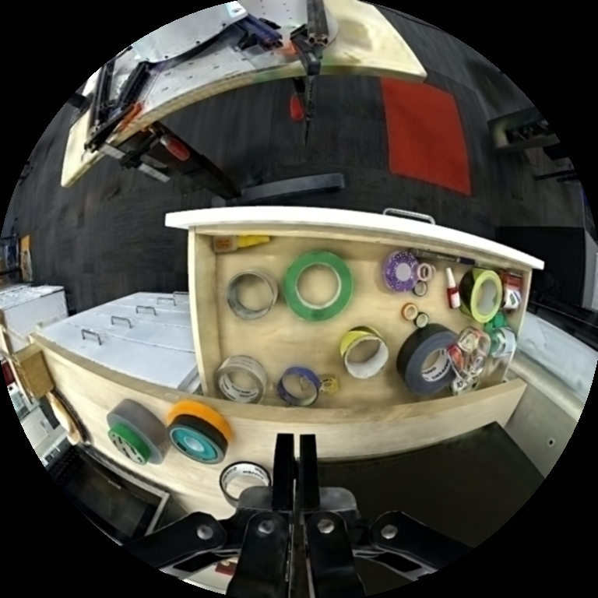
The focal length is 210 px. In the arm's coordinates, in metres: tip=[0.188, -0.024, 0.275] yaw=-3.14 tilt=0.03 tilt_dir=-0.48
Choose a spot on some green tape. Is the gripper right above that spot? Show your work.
Green tape: pixel (121, 436)
Spot straight below the gripper: (303, 298)
Gap right in the image ≈ -0.298 m
Gap up in the image ≈ -0.189 m
Image right, in the arm's axes = (cos(yaw), sin(yaw)) = (cos(-3.14), sin(-3.14)) = (-1.000, -0.002)
Image up, in the arm's axes = (-sin(yaw), cos(yaw)) = (0.002, -1.000)
Move = gap right × image right + gap up × image up = -0.298 × (-1.000, -0.002) + (-0.189) × (0.002, -1.000) = (0.298, 0.190) m
New position = tip + move = (0.188, -0.024) + (0.298, 0.190) = (0.486, 0.166) m
Length of the move = √(0.298² + 0.190²) = 0.353 m
Lined up (within 0.02 m)? 0.353 ≥ 0.02, so no
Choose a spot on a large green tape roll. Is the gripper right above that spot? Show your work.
Large green tape roll: pixel (346, 291)
Spot straight below the gripper: (303, 298)
Gap right in the image ≈ 0.074 m
Gap up in the image ≈ 0.018 m
Image right, in the arm's axes = (cos(yaw), sin(yaw)) = (cos(-3.14), sin(-3.14)) = (-1.000, -0.002)
Image up, in the arm's axes = (-sin(yaw), cos(yaw)) = (0.002, -1.000)
Move = gap right × image right + gap up × image up = 0.074 × (-1.000, -0.002) + 0.018 × (0.002, -1.000) = (-0.074, -0.018) m
New position = tip + move = (0.188, -0.024) + (-0.074, -0.018) = (0.114, -0.042) m
Length of the move = √((-0.074)² + (-0.018)²) = 0.076 m
Lined up (within 0.02 m)? 0.076 ≥ 0.02, so no
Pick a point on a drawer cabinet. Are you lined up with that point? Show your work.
Drawer cabinet: pixel (171, 361)
Spot straight below the gripper: (303, 298)
Gap right in the image ≈ -0.282 m
Gap up in the image ≈ -0.137 m
Image right, in the arm's axes = (cos(yaw), sin(yaw)) = (cos(-3.14), sin(-3.14)) = (-1.000, -0.002)
Image up, in the arm's axes = (-sin(yaw), cos(yaw)) = (0.002, -1.000)
Move = gap right × image right + gap up × image up = -0.282 × (-1.000, -0.002) + (-0.137) × (0.002, -1.000) = (0.282, 0.138) m
New position = tip + move = (0.188, -0.024) + (0.282, 0.138) = (0.470, 0.114) m
Length of the move = √(0.282² + 0.138²) = 0.314 m
Lined up (within 0.02 m)? 0.314 ≥ 0.02, so no
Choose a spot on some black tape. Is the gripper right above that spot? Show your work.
Black tape: pixel (442, 373)
Spot straight below the gripper: (303, 298)
Gap right in the image ≈ 0.307 m
Gap up in the image ≈ -0.153 m
Image right, in the arm's axes = (cos(yaw), sin(yaw)) = (cos(-3.14), sin(-3.14)) = (-1.000, -0.002)
Image up, in the arm's axes = (-sin(yaw), cos(yaw)) = (0.002, -1.000)
Move = gap right × image right + gap up × image up = 0.307 × (-1.000, -0.002) + (-0.153) × (0.002, -1.000) = (-0.307, 0.152) m
New position = tip + move = (0.188, -0.024) + (-0.307, 0.152) = (-0.119, 0.128) m
Length of the move = √((-0.307)² + 0.152²) = 0.343 m
Lined up (within 0.02 m)? 0.343 ≥ 0.02, so no
